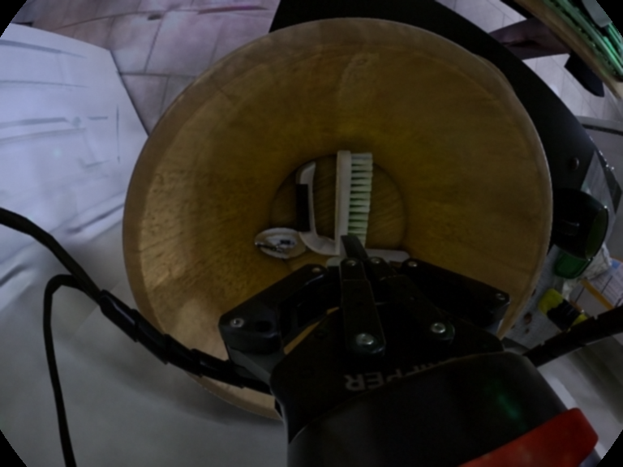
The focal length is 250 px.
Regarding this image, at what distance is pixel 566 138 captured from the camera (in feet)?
0.825

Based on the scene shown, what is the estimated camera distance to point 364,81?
0.441ft

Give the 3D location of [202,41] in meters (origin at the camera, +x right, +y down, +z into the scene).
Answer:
(-0.437, -0.769, 0.746)

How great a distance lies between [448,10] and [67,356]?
2.013ft

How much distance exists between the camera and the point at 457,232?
22.5cm

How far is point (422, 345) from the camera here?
71 mm

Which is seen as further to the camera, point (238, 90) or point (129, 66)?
point (129, 66)

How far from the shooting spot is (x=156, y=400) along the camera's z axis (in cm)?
19.2

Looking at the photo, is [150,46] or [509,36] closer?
[509,36]

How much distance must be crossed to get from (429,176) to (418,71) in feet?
0.411

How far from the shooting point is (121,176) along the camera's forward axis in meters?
0.635

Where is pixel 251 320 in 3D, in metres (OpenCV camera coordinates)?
(-0.021, 0.031, 0.085)

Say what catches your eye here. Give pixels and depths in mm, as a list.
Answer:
- metal spoon (277,247): 264 mm
- dark mug (582,217): 208 mm
- white brush (351,203): 226 mm

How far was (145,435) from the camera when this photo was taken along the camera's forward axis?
0.494 ft

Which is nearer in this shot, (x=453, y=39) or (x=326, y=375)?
(x=326, y=375)

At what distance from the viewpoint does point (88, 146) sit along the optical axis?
1.697 feet

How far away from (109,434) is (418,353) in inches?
11.06

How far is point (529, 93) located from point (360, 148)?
29.0 centimetres
